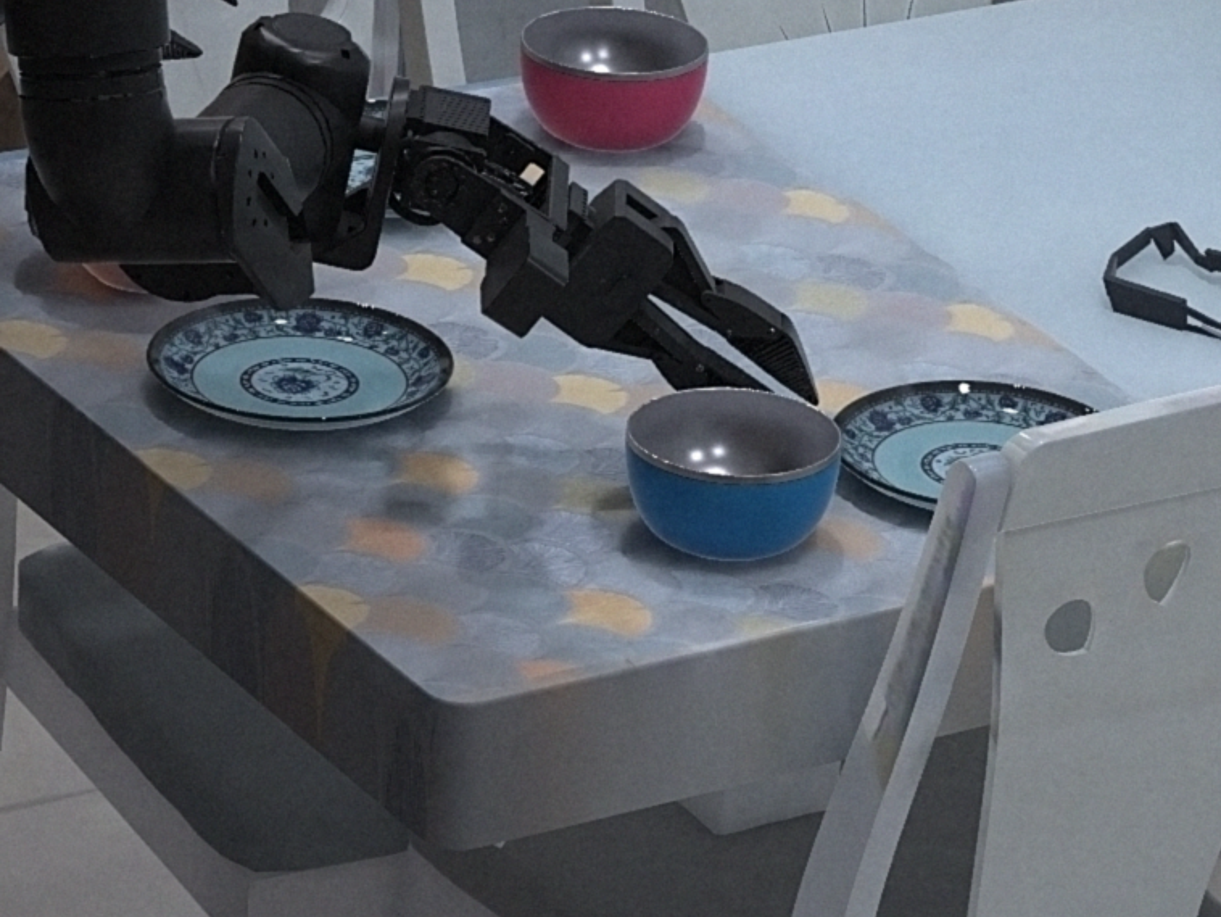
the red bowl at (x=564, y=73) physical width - 0.12 m
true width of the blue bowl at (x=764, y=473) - 0.12 m
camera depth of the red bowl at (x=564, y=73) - 4.24 m
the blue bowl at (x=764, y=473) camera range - 3.79 m
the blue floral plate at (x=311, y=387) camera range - 3.89 m
